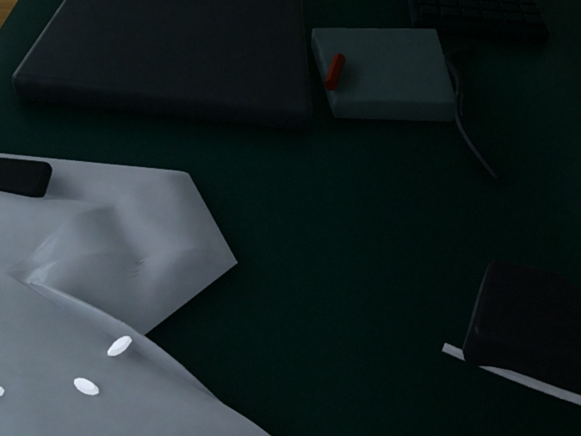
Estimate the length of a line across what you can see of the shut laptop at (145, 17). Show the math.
True size: about 21.0 cm
Opposite edges: (58, 8), (304, 35)
Size in the image = sqrt((304 - 58)^2 + (35 - 8)^2) = 247 px
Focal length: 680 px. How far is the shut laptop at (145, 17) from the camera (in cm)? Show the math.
Distance = focal length * true size / size in the image = 680 * 21.0 / 247 = 57.8 cm
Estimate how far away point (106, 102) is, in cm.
49.8
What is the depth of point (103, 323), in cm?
32.0
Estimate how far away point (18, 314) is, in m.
0.32
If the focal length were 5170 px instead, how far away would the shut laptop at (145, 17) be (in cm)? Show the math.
Distance = focal length * true size / size in the image = 5170 * 21.0 / 247 = 439.6 cm
